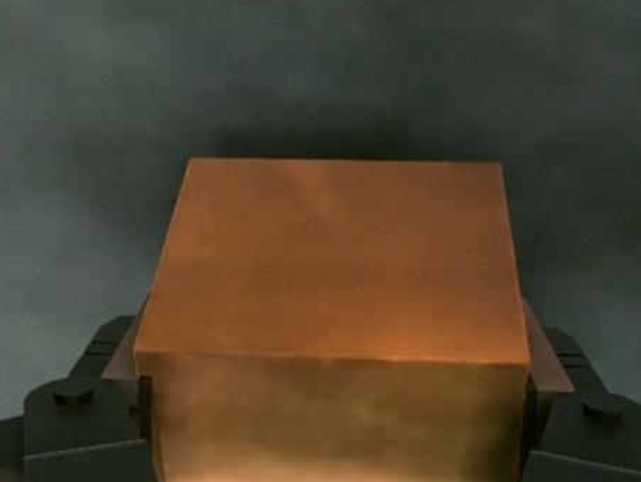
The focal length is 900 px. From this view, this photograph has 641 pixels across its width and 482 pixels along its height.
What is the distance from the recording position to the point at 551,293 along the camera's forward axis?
192mm

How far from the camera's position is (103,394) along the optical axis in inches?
4.47

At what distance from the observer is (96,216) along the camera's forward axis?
7.22 inches

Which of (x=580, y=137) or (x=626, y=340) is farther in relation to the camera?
(x=626, y=340)

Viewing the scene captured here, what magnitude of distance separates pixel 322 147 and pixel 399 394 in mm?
65

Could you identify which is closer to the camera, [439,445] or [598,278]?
[439,445]

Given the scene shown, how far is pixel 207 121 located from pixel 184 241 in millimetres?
40

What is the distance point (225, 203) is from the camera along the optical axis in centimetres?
14.4

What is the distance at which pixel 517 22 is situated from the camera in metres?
0.156

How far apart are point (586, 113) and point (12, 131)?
108mm

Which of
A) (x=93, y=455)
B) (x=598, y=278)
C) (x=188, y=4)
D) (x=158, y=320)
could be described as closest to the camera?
(x=93, y=455)

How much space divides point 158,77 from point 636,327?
0.115 metres

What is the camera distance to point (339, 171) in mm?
152

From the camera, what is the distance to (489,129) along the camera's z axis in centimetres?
16.9

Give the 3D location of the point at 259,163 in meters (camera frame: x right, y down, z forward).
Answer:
(-0.010, -0.013, 0.154)

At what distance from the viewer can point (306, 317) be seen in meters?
0.123

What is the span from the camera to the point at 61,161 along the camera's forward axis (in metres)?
0.176

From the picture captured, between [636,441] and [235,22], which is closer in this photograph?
[636,441]

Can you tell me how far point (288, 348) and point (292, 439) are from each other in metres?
0.016

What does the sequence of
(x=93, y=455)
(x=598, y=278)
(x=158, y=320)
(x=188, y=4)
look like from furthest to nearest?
(x=598, y=278) → (x=188, y=4) → (x=158, y=320) → (x=93, y=455)

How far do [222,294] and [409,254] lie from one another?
2.8cm

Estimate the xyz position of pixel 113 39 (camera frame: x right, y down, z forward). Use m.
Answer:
(-0.037, -0.036, 0.160)

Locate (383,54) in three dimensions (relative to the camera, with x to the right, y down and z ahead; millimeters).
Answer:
(11, -33, 160)
